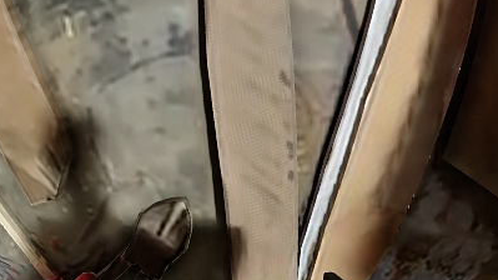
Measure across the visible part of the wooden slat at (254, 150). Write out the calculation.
True size: about 3.6 cm
Edge pixels: (218, 153), (296, 148)
Size in the image = sqrt((296 - 218)^2 + (153 - 148)^2) = 78 px
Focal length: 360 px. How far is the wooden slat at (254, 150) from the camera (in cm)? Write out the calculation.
Distance from the camera = focal length * true size / size in the image = 360 * 3.6 / 78 = 16.6 cm
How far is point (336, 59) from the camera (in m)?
0.164
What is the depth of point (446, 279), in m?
0.186
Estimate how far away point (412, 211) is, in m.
0.175
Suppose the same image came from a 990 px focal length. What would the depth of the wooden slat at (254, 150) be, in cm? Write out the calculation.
Distance from the camera = focal length * true size / size in the image = 990 * 3.6 / 78 = 45.7 cm
